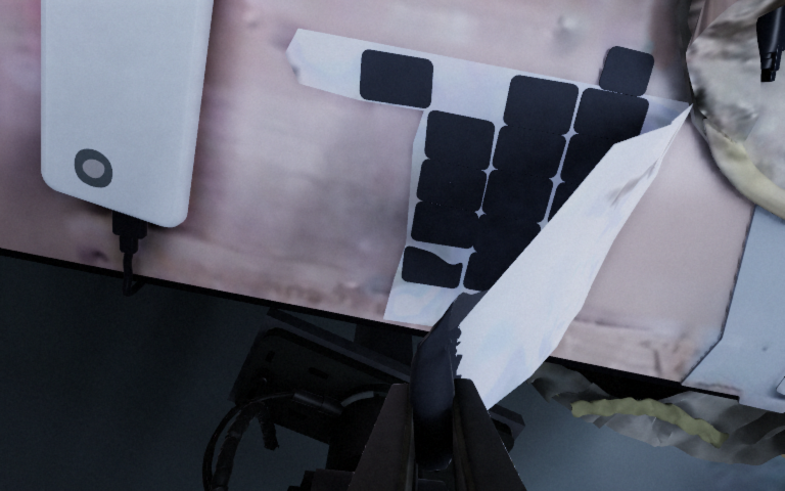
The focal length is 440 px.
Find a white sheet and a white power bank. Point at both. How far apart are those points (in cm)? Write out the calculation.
White sheet: pixel (474, 273), depth ~ 28.3 cm
White power bank: pixel (141, 72), depth ~ 22.9 cm
Difference in the image plane ~ 21.5 cm
Depth difference = 28.3 - 22.9 = 5.4 cm
Distance = sqrt(difference in the image plane**2 + depth difference**2) = sqrt(21.5**2 + 5.4**2) = 22.2 cm
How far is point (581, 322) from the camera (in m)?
0.30
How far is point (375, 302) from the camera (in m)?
0.29
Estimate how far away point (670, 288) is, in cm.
28.9
